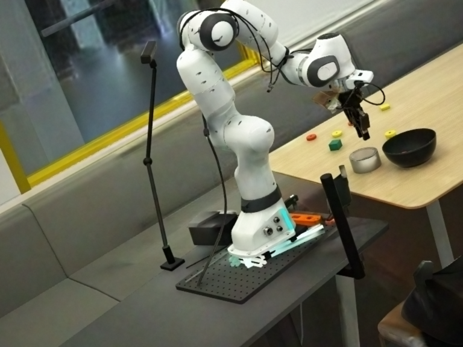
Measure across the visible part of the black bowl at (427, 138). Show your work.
Real size ~ 15.9 cm
Opposite edges: (385, 155), (436, 142)
Size in the image = sqrt((436 - 385)**2 + (155 - 142)**2) = 53 px
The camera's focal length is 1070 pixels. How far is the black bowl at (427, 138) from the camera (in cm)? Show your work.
Distance = focal length * real size / size in the image = 1070 * 15.9 / 53 = 321.0 cm
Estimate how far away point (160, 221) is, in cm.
342.2
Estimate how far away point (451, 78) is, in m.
3.865
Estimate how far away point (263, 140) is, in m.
3.023
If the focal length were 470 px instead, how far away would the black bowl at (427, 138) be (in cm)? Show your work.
Distance = focal length * real size / size in the image = 470 * 15.9 / 53 = 141.0 cm
